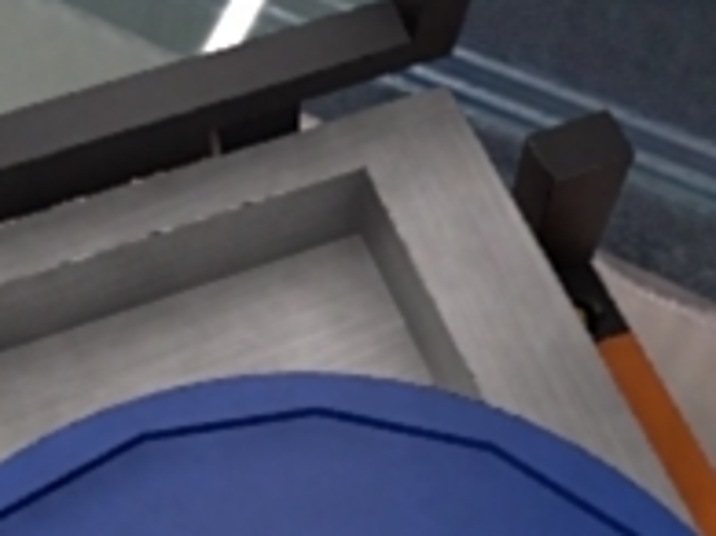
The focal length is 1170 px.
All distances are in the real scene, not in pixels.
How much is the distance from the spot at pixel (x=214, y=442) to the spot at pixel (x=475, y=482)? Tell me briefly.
It comes to 0.019 meters.
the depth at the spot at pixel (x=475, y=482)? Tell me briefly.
0.081 meters, roughly.
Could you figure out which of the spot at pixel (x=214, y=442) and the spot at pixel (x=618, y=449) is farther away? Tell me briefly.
The spot at pixel (x=618, y=449).
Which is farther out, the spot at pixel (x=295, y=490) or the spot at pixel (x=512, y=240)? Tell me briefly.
The spot at pixel (x=512, y=240) lies farther out.
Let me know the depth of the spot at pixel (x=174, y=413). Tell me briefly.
Maybe 0.081 meters.
